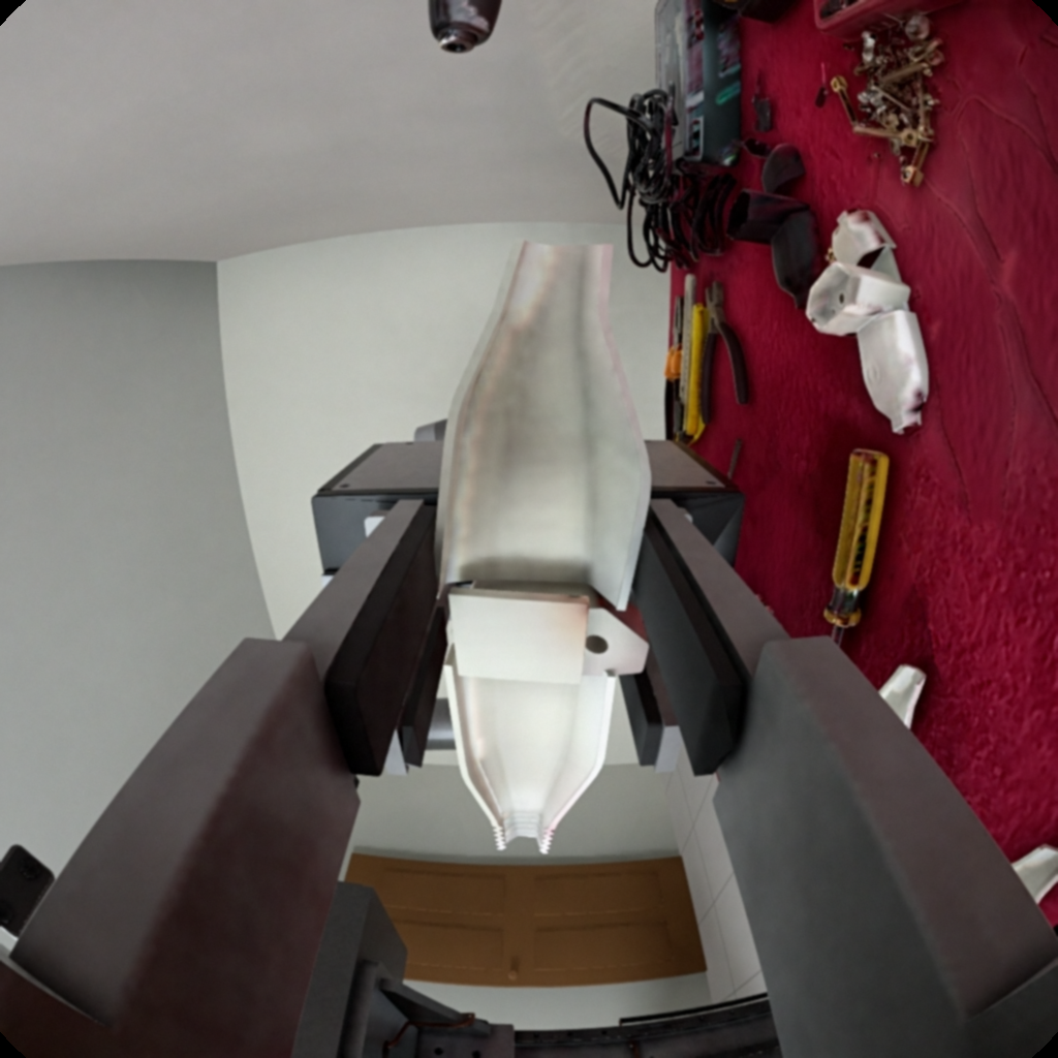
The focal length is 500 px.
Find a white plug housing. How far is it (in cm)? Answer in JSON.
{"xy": [545, 658], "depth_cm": 8.1}
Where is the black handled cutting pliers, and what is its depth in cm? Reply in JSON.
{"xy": [741, 383], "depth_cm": 30.8}
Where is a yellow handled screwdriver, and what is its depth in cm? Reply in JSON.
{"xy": [863, 519], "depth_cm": 17.3}
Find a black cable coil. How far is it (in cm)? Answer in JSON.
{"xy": [708, 204], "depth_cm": 28.8}
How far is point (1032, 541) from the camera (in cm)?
9.6
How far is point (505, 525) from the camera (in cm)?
8.3
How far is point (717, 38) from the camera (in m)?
0.209
